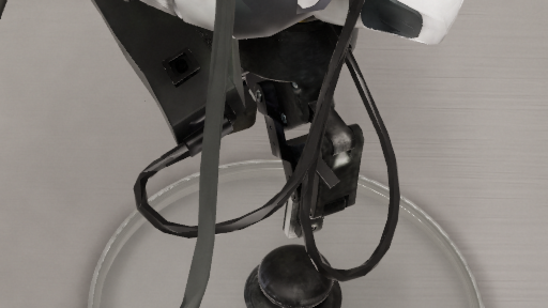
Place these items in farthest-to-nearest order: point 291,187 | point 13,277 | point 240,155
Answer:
point 240,155 > point 13,277 > point 291,187

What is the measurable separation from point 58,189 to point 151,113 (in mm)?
90

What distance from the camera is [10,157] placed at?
1.284 m

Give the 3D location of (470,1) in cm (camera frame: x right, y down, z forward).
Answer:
(14.2, -11.0, 141.2)

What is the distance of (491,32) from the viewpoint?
4.572 feet

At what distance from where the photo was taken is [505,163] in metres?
1.317

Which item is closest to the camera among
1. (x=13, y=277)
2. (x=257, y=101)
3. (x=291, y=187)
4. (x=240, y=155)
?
(x=291, y=187)

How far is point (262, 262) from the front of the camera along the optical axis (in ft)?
3.863

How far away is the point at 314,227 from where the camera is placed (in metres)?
1.066

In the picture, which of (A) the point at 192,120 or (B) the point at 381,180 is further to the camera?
(B) the point at 381,180

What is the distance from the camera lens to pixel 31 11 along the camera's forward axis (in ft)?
4.492

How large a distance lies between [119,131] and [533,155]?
0.280 meters

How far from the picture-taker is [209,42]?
36.41 inches

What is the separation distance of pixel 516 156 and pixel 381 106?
98 millimetres

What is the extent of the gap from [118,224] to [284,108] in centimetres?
26.7

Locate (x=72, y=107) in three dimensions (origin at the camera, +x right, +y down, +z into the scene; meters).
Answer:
(-0.136, -0.031, 1.316)

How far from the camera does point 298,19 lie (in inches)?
33.34

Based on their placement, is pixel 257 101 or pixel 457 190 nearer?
pixel 257 101

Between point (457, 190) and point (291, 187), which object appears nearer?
point (291, 187)

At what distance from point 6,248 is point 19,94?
130 mm

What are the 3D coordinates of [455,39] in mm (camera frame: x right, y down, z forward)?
(129, -82, 1387)

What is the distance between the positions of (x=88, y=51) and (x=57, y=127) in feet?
0.236

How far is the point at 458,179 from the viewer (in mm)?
1305
